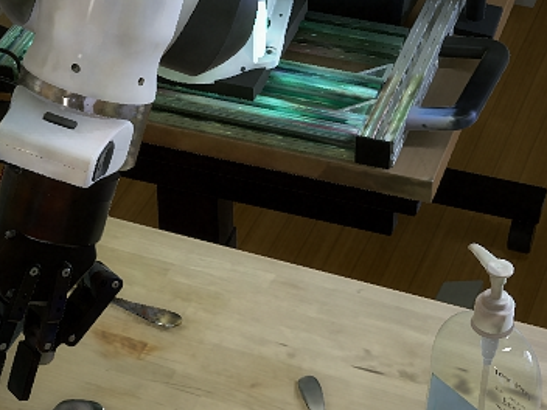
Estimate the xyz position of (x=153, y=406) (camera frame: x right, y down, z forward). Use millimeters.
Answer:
(-112, 188, 1439)

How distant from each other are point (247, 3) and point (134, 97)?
138mm

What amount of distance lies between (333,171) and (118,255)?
0.283 m

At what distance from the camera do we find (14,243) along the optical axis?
99.3 centimetres

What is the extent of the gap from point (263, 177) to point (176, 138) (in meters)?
0.111

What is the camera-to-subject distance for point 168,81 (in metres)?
1.786

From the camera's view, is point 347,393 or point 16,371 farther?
point 347,393

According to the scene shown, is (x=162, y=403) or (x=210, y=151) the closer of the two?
(x=162, y=403)

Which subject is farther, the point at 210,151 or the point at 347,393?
the point at 210,151

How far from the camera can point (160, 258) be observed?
1601 millimetres

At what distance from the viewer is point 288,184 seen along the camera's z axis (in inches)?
70.64

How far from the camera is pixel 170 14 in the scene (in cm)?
95.8

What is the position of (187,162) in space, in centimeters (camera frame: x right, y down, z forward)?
(-10.2, -5.1, 182.4)

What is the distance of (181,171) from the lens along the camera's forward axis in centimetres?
184.4

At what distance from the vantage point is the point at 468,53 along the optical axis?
1.867m

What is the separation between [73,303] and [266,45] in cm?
79.5

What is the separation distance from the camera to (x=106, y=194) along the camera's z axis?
993mm
